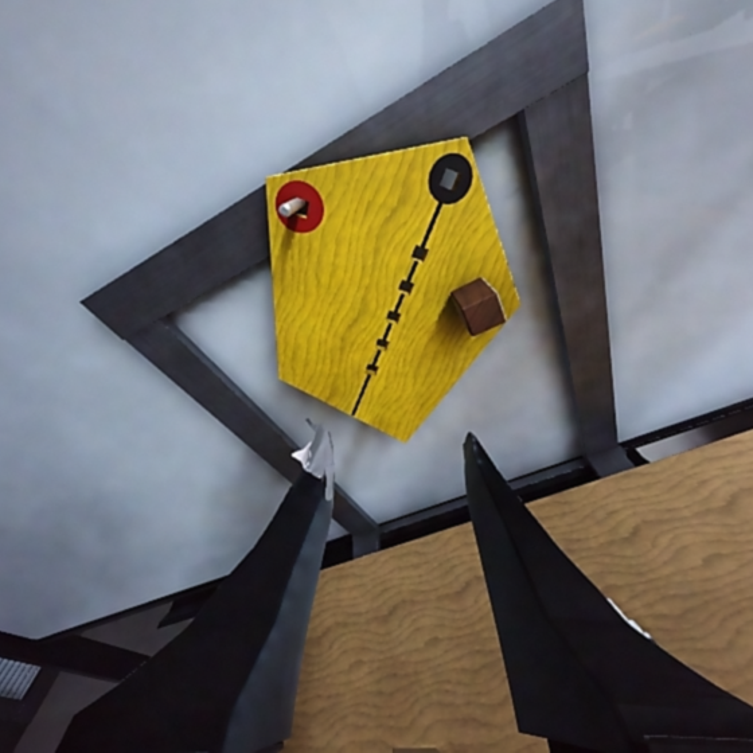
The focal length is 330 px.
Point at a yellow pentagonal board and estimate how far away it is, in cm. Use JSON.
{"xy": [359, 256], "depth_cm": 17.9}
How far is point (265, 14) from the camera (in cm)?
14.1
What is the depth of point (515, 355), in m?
0.255
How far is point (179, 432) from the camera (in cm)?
27.7
